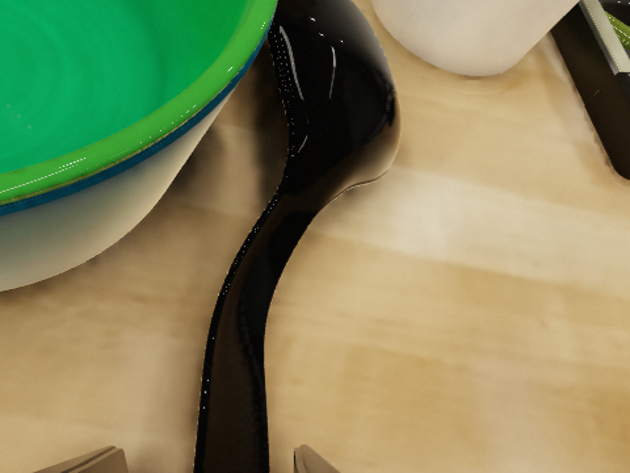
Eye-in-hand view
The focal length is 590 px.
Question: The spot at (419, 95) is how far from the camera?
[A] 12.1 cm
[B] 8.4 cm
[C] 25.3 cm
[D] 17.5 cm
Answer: [D]

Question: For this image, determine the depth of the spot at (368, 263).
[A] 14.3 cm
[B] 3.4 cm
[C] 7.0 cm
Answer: [A]

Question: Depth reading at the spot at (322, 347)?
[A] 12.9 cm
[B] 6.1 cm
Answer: [A]

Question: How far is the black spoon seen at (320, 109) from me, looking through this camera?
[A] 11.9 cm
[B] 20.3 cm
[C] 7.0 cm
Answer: [A]

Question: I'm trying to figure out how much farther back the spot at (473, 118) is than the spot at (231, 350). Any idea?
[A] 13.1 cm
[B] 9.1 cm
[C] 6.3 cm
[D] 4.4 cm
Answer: [C]

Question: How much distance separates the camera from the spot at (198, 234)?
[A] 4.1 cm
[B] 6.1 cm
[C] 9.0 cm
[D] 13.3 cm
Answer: [D]

